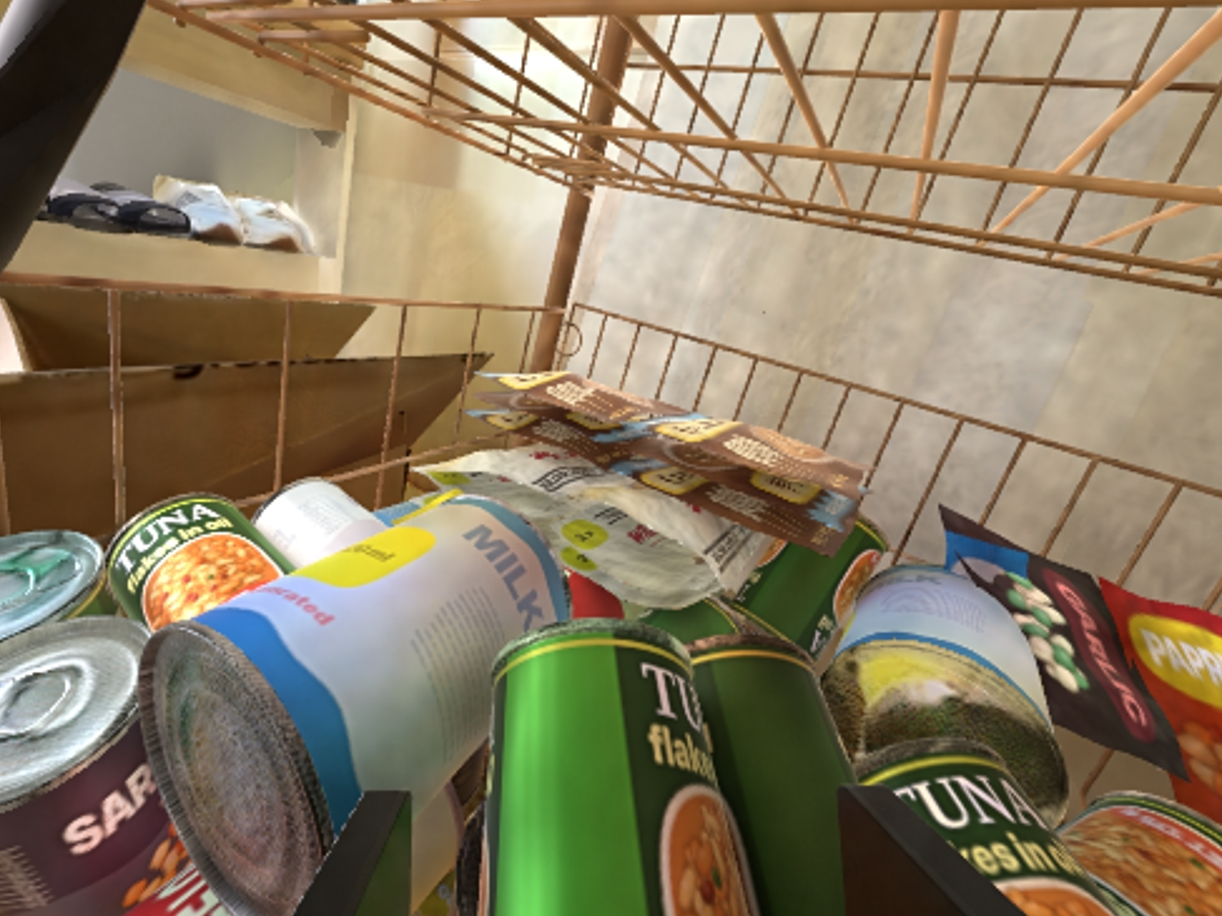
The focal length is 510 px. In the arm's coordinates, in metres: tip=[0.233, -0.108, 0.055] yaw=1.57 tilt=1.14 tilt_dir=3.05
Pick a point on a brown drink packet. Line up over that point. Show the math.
Brown drink packet: pixel (733, 475)
Spot straight below the gripper: (602, 892)
Offset right in the image ≈ 0.081 m
Offset up in the image ≈ 0.171 m
Image right, in the arm's axes = (cos(yaw), sin(yaw)) = (cos(1.57), sin(1.57)) = (0.001, 1.000)
Image up, in the arm's axes = (-sin(yaw), cos(yaw)) = (-1.000, 0.001)
Move = offset right × image right + offset up × image up = 0.081 × (0.001, 1.000) + 0.171 × (-1.000, 0.001) = (-0.171, 0.081) m
Target = tip + move = (0.233, -0.108) + (-0.171, 0.081) = (0.062, -0.027) m
Length of the move = √((-0.171)² + 0.081²) = 0.189 m
Already lined up (within 0.02 m)? 0.189 ≥ 0.02, so no
